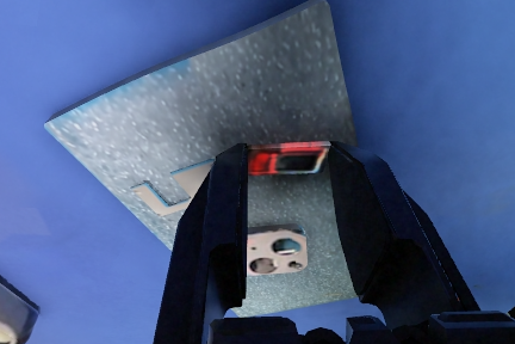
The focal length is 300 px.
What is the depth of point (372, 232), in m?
0.070
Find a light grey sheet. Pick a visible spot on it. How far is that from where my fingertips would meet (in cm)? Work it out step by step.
Where the fingertips would meet: pixel (287, 147), depth: about 10.8 cm
Light grey sheet: pixel (217, 84), depth: about 9.3 cm
Forward = object depth - fingertip depth = 9.3 - 10.8 = -1.5 cm
Right of the fingertips: about -2.3 cm
Down from the fingertips: about -1.7 cm
Distance = sqrt(forward^2 + right^2 + down^2) = sqrt((-1.5)^2 + (-2.3)^2 + (-1.7)^2) = 3.2 cm
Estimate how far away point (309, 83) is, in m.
0.094
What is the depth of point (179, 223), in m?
0.073
